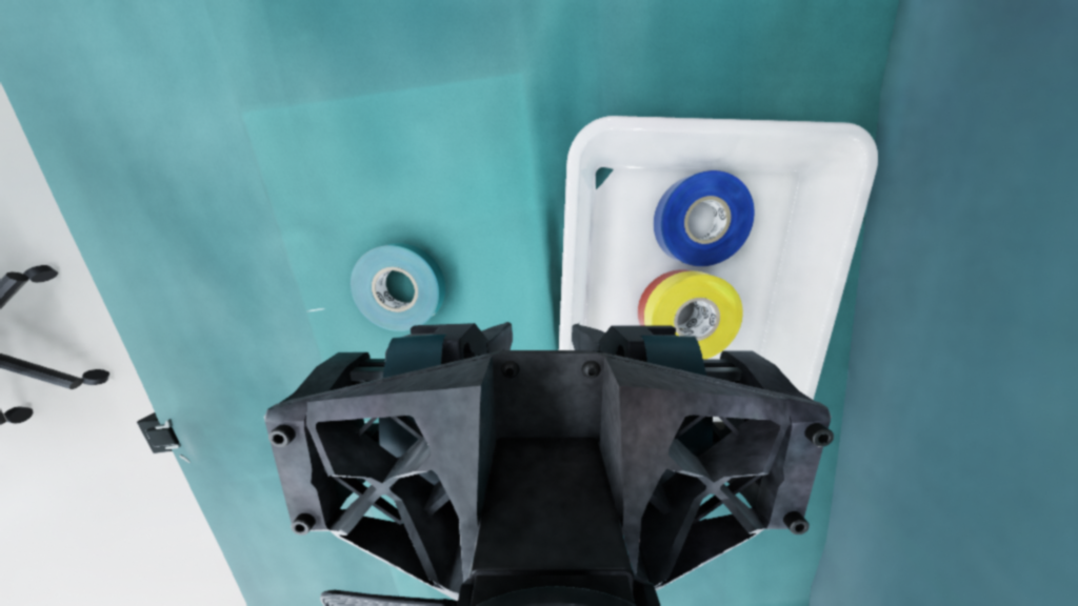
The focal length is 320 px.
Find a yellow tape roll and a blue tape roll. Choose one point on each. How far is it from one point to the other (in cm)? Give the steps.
Yellow tape roll: at (659, 304), depth ≈ 25.8 cm
Blue tape roll: at (726, 236), depth ≈ 26.3 cm
Gap in the image plane ≈ 8.1 cm
Depth gap = 26.3 - 25.8 = 0.5 cm
Distance = √(gap in the image plane² + depth gap²) = √(8.1² + 0.5²) = 8.1 cm
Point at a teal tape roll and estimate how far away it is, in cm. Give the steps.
Pixel: (367, 268)
Edges: (357, 307), (438, 266)
Span in the image = √((438 - 357)² + (307 - 266)²) = 91 px
True span ≈ 7.6 cm
Depth = focal length × true span / span in the image = 320 × 7.6 / 91 = 26.7 cm
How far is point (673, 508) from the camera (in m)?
0.087
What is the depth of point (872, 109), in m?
0.259
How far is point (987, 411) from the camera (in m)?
0.237
